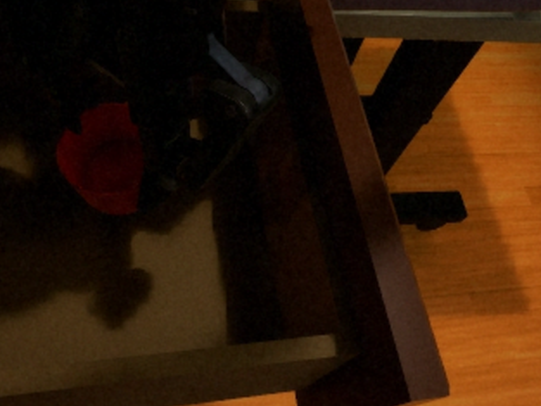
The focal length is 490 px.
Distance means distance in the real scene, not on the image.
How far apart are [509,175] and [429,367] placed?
4.584 feet

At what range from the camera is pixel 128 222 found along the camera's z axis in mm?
327

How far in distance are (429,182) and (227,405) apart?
2.623ft

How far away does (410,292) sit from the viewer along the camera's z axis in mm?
203

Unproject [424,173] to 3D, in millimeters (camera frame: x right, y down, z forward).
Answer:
(412, -75, 1381)

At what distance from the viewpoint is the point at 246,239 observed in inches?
13.39

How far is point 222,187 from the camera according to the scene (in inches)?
14.06

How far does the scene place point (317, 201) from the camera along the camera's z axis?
0.847 ft

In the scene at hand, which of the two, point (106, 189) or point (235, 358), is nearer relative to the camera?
point (235, 358)

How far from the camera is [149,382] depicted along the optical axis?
203 millimetres

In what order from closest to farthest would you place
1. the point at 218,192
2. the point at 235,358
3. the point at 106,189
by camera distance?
1. the point at 235,358
2. the point at 106,189
3. the point at 218,192

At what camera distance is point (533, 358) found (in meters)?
1.167

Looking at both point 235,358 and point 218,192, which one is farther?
point 218,192

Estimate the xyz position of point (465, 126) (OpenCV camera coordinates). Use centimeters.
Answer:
(56.3, -21.6, 150.4)

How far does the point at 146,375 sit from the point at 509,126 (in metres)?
1.569

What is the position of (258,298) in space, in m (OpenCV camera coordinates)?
(-0.008, 0.063, 0.320)

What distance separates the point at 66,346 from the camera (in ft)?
0.912

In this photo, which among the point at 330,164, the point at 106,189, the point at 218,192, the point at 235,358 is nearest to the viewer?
the point at 235,358

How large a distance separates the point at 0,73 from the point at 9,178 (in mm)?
69

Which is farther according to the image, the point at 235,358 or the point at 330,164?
the point at 330,164

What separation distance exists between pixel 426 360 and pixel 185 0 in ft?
0.516

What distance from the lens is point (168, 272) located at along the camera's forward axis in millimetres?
316

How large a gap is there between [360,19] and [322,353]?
306mm
